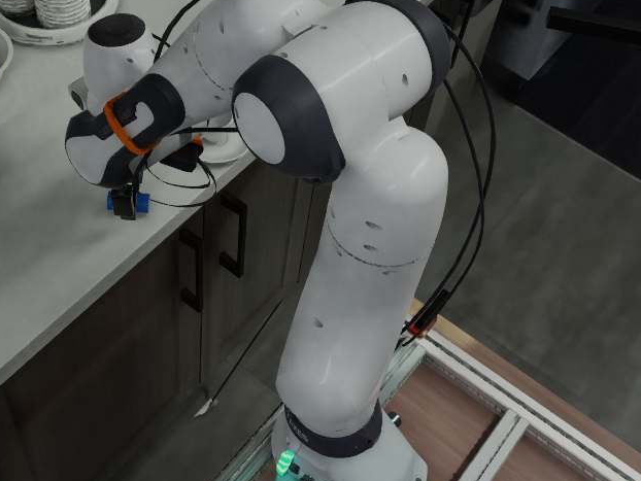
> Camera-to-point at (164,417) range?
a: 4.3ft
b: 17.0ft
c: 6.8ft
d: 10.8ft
c: 6.8ft
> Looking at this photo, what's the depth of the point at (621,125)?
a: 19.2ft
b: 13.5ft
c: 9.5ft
c: 9.5ft
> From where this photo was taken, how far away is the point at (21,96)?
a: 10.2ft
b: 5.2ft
b: 5.2ft
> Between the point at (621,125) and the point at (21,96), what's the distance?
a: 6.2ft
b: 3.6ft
a: 6.2ft
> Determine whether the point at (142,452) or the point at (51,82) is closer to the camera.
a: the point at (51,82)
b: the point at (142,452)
a: the point at (51,82)
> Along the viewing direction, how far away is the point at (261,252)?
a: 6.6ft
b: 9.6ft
a: 6.6ft
